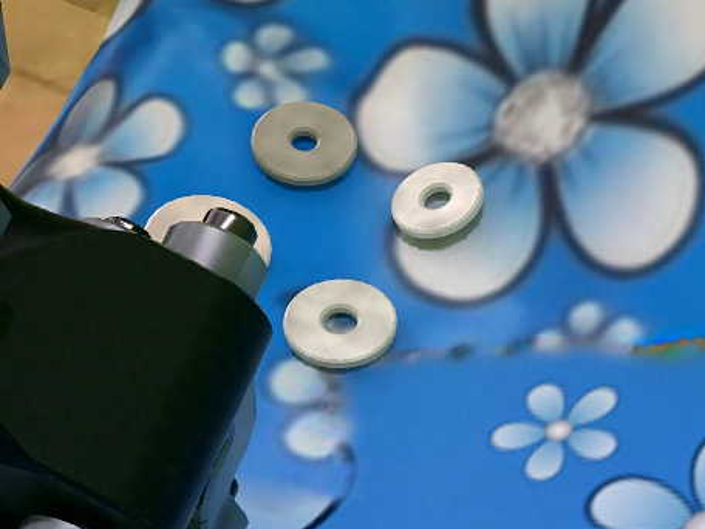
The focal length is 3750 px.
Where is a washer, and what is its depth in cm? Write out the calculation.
Location: (285, 124)
Edge pixels: (250, 143), (357, 143)
Size in the image = 357 - 250 = 107 px
Actual size: about 1.6 cm
Depth = focal length * actual size / size in the image = 3750 * 1.6 / 107 = 56.1 cm
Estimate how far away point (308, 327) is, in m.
0.541
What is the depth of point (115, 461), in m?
0.323
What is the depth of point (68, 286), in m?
0.326
